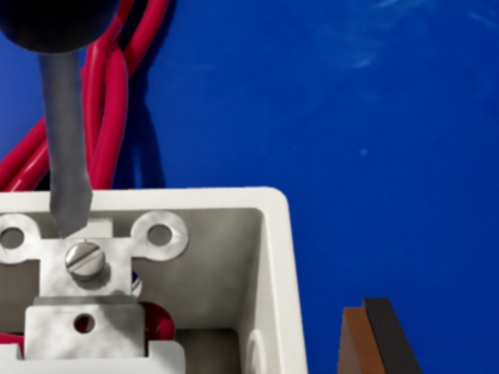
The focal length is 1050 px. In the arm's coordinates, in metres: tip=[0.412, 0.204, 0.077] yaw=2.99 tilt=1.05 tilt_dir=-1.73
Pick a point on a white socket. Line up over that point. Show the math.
White socket: pixel (65, 299)
Where the gripper would land: (89, 362)
Gap right in the image ≈ -0.004 m
Gap up in the image ≈ 0.011 m
Image right, in the arm's axes = (cos(yaw), sin(yaw)) = (cos(2.99), sin(2.99)) = (-0.989, 0.151)
Image up, in the arm's axes = (-sin(yaw), cos(yaw)) = (-0.151, -0.989)
Move = gap right × image right + gap up × image up = -0.004 × (-0.989, 0.151) + 0.011 × (-0.151, -0.989) = (0.002, -0.011) m
Goal = tip + move = (0.412, 0.204) + (0.002, -0.011) = (0.414, 0.193) m
Distance to move = √(0.002² + (-0.011)²) = 0.011 m
Lined up before moving (within 0.02 m)? 0.011 < 0.02, so yes
